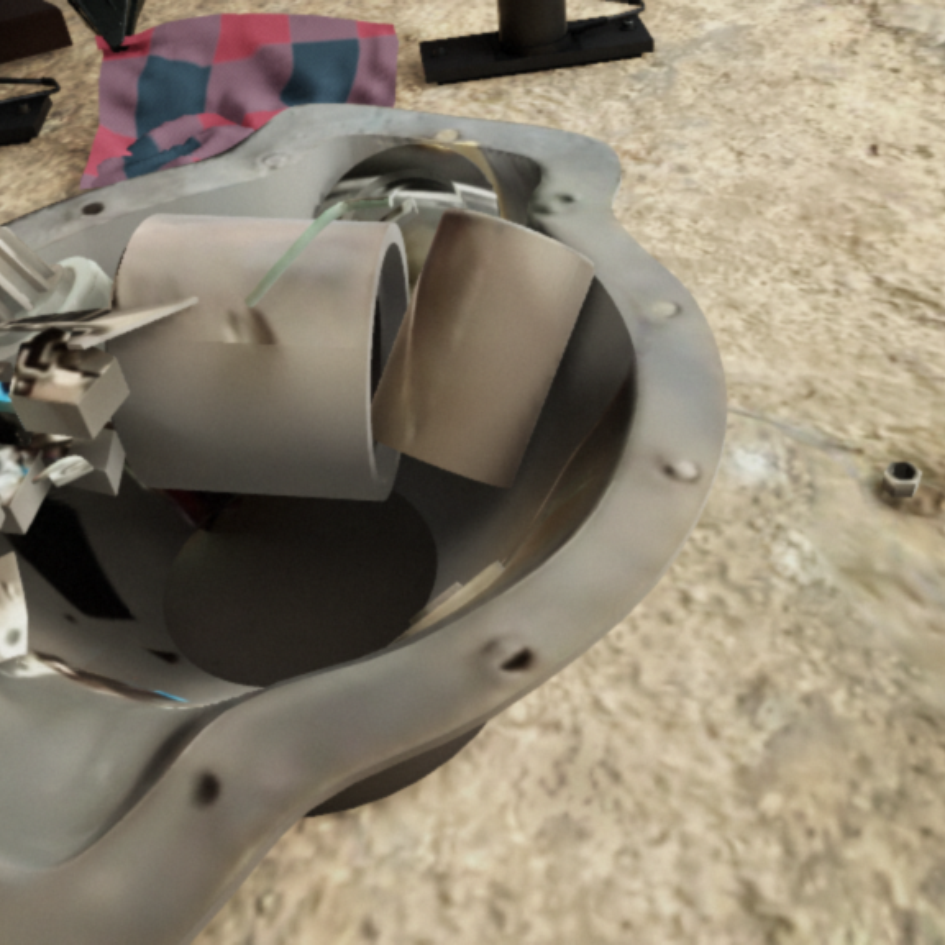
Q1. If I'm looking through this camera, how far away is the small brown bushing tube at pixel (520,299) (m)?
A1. Approx. 0.394 m.

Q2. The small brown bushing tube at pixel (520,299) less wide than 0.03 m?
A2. No.

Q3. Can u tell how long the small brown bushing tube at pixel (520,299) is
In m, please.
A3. Approx. 0.095 m.

